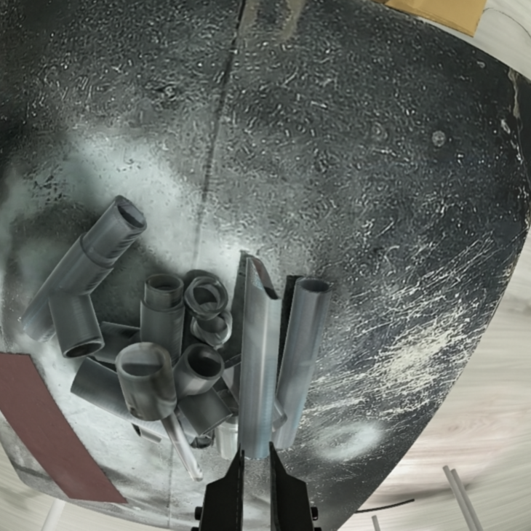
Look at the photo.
Input: Is the robot's tool lined up with the grey pipe ring near (215, 337), allowing 0.022 m of error?
Output: No.
Input: What move in the gripper's own frame would carry the fingertips to the long grey pipe near (257, 444) in metres?
Output: Right by 0.001 m, then down by 0.031 m, then forward by 0.037 m.
Input: What's the left-right and up-down distance between where the gripper is pointing and the grey hollow cylinder near (145, 399) in metres?
Output: Left by 0.061 m, then up by 0.004 m.
Input: left/right + up/down from the tool axis to the grey pipe tee fitting near (69, 294)
Give it in metres.
Output: Left by 0.111 m, then up by 0.058 m.
Input: By how much should the gripper move forward to bring its tips level with the grey hollow cylinder near (145, 399) in metres?
Output: 0.028 m.
